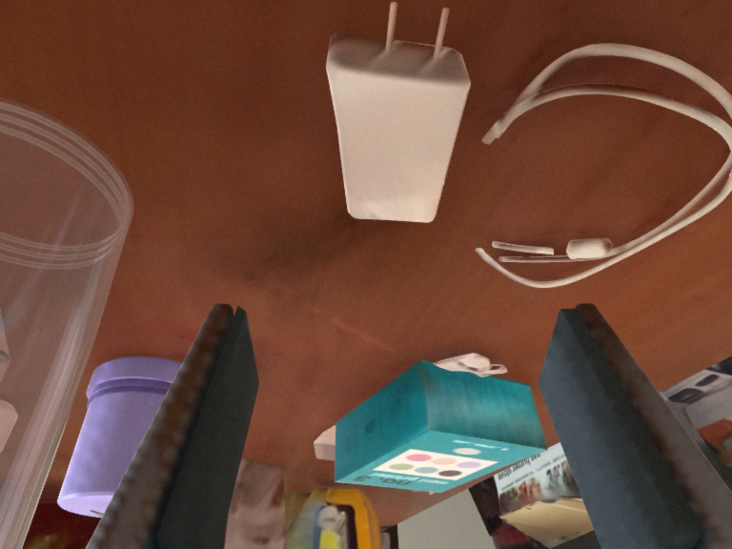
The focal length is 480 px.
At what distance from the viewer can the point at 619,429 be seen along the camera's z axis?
0.070 meters

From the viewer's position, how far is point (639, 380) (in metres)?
0.075

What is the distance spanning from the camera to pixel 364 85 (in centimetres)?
12.8

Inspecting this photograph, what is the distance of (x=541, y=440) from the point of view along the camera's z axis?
313 mm

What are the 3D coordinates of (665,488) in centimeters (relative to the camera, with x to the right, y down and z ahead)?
(3.8, 2.7, 6.1)

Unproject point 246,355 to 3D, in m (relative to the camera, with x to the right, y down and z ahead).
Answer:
(-0.023, 0.015, 0.092)

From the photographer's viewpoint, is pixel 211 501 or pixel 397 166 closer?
pixel 211 501

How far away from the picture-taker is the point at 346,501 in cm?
52.7

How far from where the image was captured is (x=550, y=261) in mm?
220

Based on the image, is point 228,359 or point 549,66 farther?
point 549,66

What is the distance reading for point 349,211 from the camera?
0.162 metres

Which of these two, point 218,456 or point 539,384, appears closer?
point 218,456

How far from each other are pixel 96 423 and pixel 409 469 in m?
0.203

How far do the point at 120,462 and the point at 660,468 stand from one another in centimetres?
26.6

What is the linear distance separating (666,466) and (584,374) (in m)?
0.020

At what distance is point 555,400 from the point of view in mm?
94

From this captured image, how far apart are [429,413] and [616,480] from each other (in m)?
0.218
